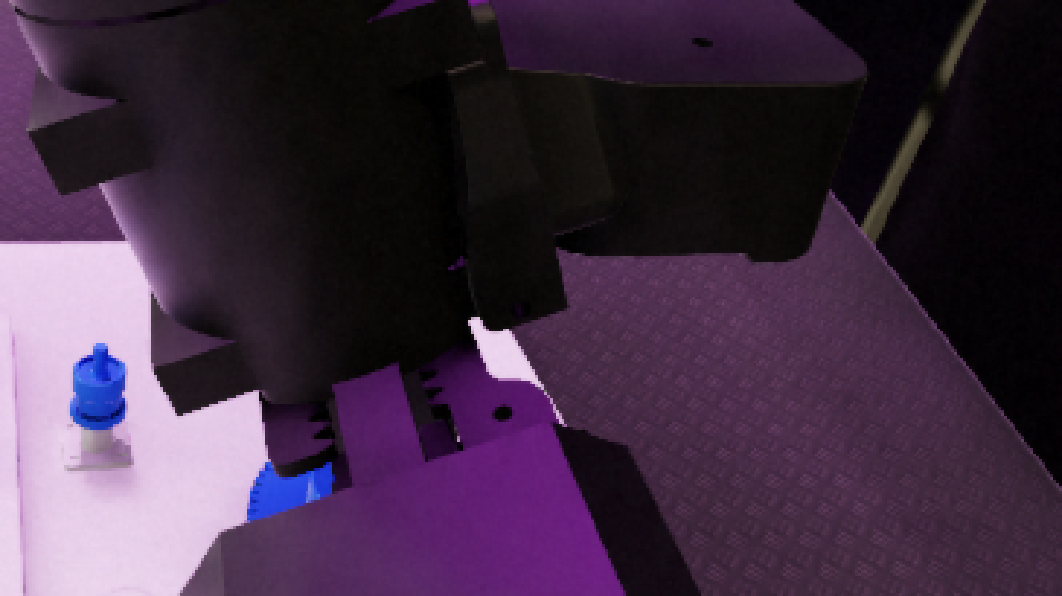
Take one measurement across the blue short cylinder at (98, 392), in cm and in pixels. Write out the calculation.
True span ≈ 2.4 cm
Endpoints: (98, 343), (98, 430)
Span in pixels = 430 - 343 = 87 px
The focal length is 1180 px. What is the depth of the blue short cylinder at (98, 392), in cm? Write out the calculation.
Distance from the camera = focal length · true span / span in pixels = 1180 · 2.4 / 87 = 32.6 cm
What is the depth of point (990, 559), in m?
0.36
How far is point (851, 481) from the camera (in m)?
0.38
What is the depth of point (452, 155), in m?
0.17
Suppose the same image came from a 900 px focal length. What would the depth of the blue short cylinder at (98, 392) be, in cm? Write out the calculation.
Distance from the camera = focal length · true span / span in pixels = 900 · 2.4 / 87 = 24.8 cm
